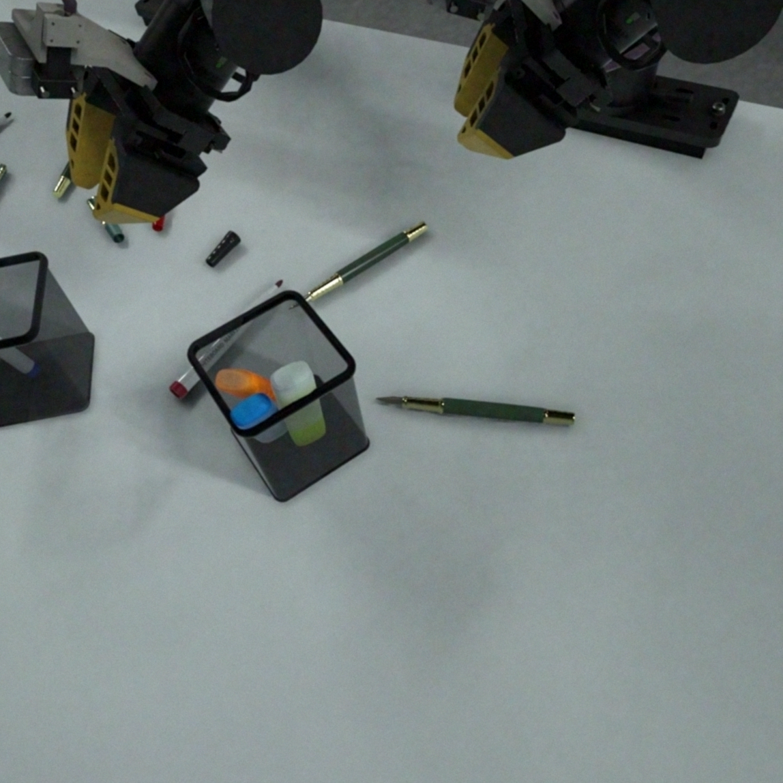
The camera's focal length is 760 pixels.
Input: Compare the depth of the blue highlighter cap at x=251, y=411 and the dark green fountain pen at x=483, y=412; which is closer to the camera?
Output: the blue highlighter cap
Input: Can you see whether the green highlighter at x=290, y=389 or the dark grey pen holder at x=34, y=345 is farther from the camera?
Output: the dark grey pen holder
